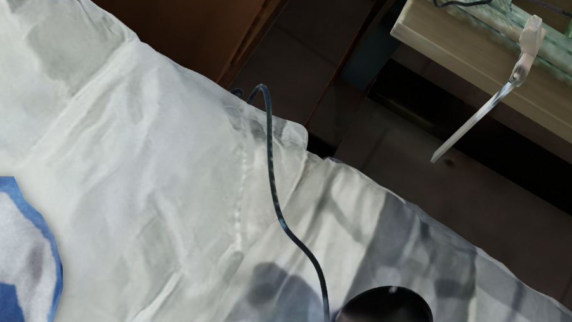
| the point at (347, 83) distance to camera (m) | 2.08 |
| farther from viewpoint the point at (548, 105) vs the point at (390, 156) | point at (390, 156) |
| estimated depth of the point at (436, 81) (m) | 2.31 |
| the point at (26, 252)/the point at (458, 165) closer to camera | point at (26, 252) |
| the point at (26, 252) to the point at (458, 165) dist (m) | 1.18 |
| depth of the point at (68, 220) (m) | 1.30 |
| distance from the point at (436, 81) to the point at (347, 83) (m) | 0.30 |
